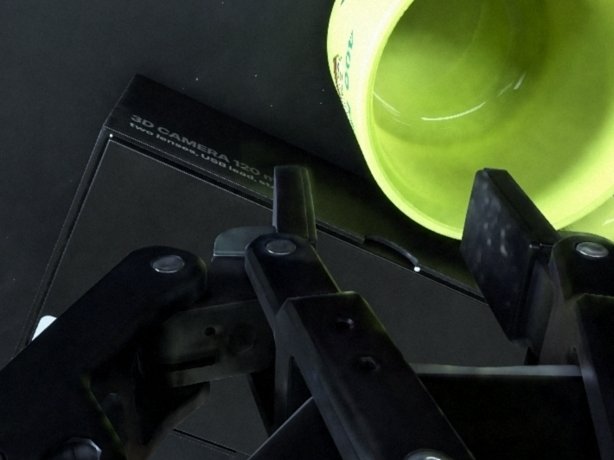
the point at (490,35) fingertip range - 14 cm
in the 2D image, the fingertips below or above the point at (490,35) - below
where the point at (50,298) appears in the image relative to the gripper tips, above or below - below
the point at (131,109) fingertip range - 11 cm
